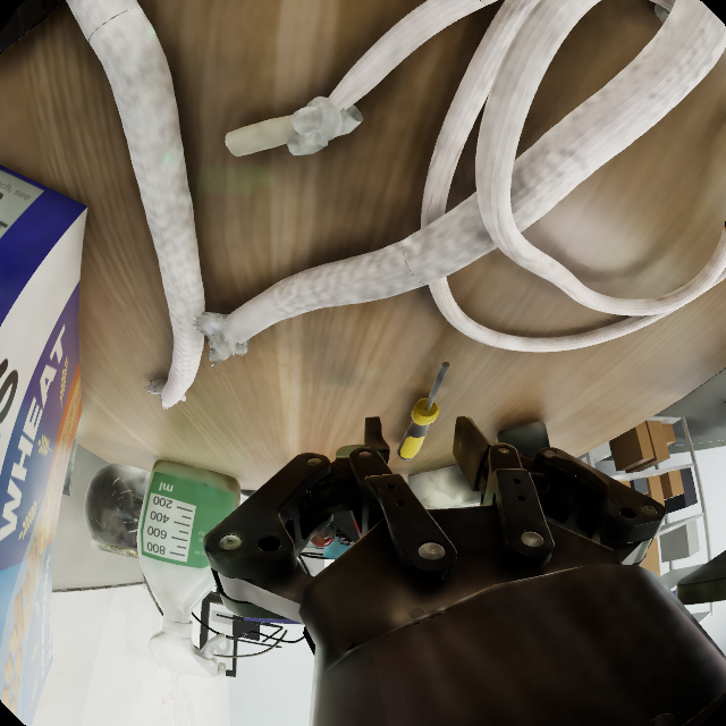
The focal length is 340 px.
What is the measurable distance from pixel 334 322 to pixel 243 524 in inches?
3.08

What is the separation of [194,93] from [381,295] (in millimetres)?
71

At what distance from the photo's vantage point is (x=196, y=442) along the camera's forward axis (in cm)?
27.1

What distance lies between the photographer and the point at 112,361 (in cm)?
15.5

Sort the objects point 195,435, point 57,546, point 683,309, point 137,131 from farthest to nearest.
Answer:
point 57,546
point 195,435
point 683,309
point 137,131

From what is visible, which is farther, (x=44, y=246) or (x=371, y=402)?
(x=371, y=402)

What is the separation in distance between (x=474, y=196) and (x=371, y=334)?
0.074 metres

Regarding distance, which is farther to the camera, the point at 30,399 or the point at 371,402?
the point at 371,402

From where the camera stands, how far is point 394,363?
0.498ft

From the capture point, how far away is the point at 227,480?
0.366 metres

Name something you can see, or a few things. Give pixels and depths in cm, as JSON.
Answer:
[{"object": "thick white rope", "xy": [140, 82], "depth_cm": 4.0}, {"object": "white strings", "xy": [523, 62], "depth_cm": 2.8}, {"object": "screwdriver", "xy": [406, 449], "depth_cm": 21.6}]

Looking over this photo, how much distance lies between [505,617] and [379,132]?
0.092m

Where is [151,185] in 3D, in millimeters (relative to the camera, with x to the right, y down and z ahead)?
(-49, -41, 61)

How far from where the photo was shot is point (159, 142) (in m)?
0.054

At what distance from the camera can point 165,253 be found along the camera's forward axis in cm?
8.0

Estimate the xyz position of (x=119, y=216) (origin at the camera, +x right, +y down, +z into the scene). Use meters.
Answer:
(-0.076, -0.046, 0.080)

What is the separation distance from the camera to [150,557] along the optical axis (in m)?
0.274

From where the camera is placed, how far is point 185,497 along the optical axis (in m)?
0.322
